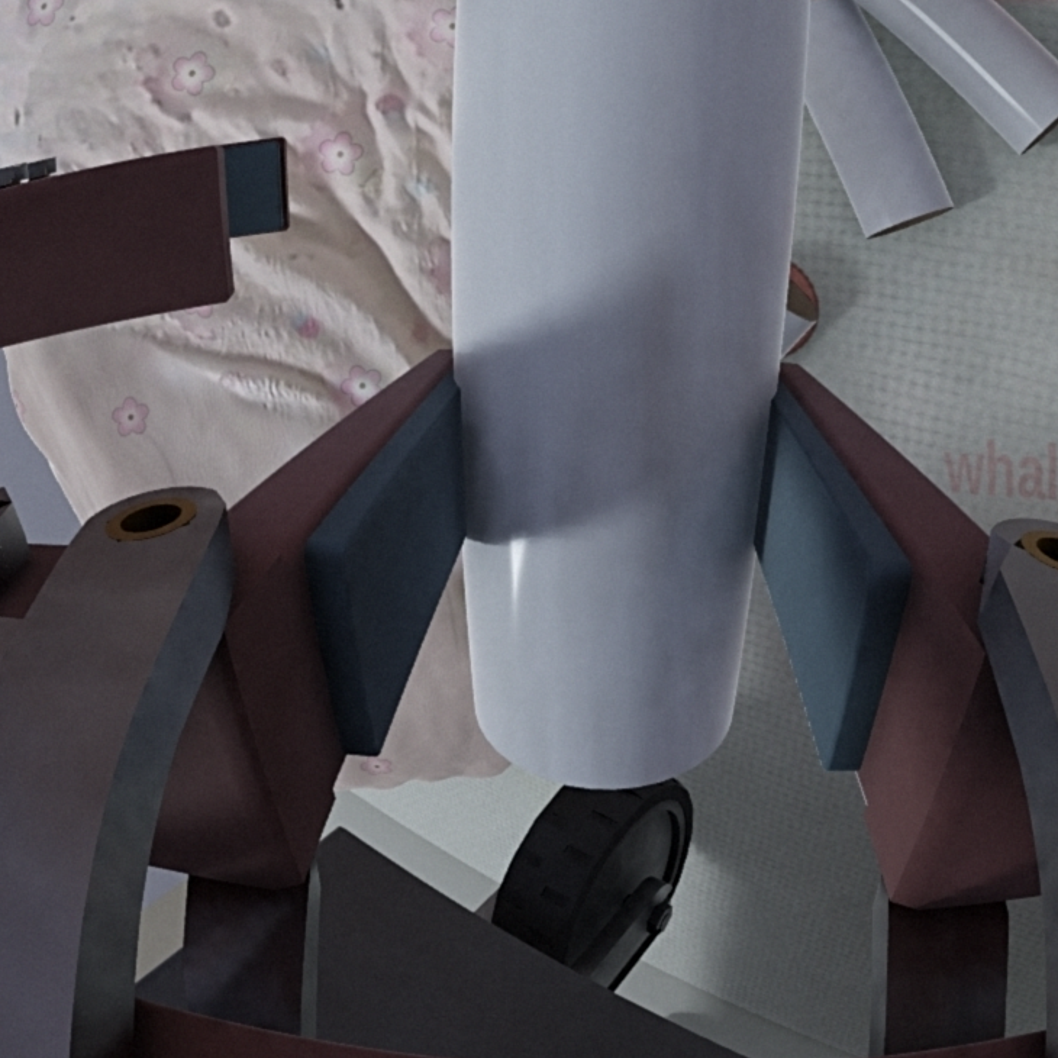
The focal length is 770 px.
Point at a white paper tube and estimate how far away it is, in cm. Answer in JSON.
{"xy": [628, 39], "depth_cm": 5.9}
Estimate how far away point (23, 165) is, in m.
0.116
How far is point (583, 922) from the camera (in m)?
0.397
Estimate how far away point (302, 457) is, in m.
0.062
